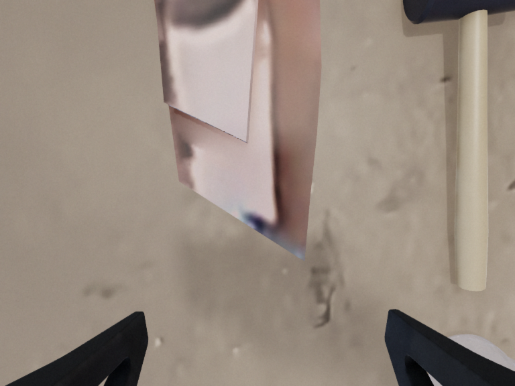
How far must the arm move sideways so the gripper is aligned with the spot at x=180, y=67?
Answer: About 37 millimeters left.
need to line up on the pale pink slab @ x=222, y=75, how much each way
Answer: Go 18 millimeters left and 86 millimeters up.
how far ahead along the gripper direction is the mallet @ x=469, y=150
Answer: Still 168 millimeters.
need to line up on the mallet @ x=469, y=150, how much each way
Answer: 176 millimeters right and 30 millimeters up to line up with the mallet @ x=469, y=150.
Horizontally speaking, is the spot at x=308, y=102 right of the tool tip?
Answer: yes
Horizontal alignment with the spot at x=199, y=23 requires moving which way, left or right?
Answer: My answer: left.
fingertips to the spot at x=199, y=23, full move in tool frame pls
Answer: Using the gripper's own axes, the move from the fingertips to the spot at x=199, y=23 is 28 millimeters left, 107 millimeters up and 57 millimeters forward.
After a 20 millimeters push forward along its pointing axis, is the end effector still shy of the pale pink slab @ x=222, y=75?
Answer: yes
